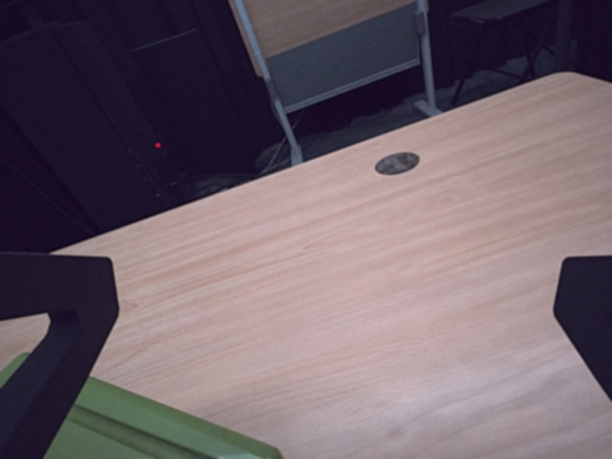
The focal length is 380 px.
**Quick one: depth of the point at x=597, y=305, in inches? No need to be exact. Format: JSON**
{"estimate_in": 3}

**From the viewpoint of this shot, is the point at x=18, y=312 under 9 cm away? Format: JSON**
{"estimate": true}

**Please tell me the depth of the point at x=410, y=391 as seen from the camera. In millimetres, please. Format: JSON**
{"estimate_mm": 218}

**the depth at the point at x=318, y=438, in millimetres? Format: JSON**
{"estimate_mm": 213}

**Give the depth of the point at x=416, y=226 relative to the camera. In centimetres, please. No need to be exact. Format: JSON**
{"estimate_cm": 33}

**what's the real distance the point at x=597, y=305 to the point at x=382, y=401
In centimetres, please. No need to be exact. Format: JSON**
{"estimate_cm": 17}

